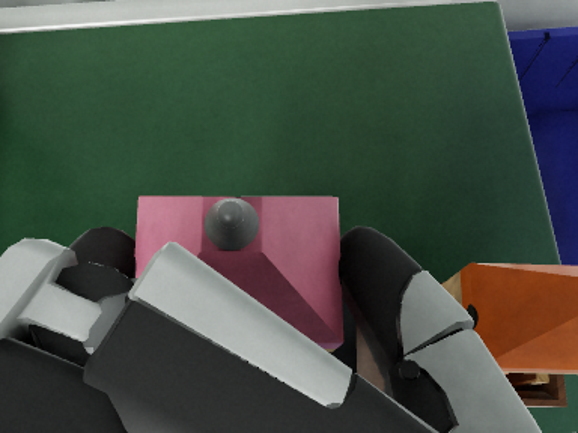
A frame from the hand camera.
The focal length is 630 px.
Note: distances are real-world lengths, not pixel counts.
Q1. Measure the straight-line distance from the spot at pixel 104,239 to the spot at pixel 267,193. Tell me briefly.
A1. roughly 27.6 cm

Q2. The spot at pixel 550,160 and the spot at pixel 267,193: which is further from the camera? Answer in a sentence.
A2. The spot at pixel 550,160 is deeper.

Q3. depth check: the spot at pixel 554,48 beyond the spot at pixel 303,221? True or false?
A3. true

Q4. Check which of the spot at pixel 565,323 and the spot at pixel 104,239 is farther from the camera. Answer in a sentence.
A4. It would be the spot at pixel 565,323.

